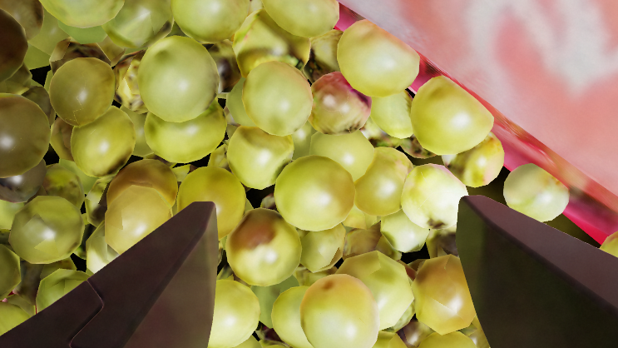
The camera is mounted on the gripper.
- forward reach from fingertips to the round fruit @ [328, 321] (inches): 3.4
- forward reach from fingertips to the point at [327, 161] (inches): 5.2
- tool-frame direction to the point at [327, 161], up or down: down
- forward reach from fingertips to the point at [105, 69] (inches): 5.3
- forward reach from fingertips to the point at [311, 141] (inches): 5.9
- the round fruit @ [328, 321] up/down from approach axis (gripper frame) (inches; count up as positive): -3.6
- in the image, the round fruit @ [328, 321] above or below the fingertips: below
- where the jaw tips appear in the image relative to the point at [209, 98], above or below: below
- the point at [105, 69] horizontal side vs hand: left
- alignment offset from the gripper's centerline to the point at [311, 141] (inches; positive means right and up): 0.2, -1.8
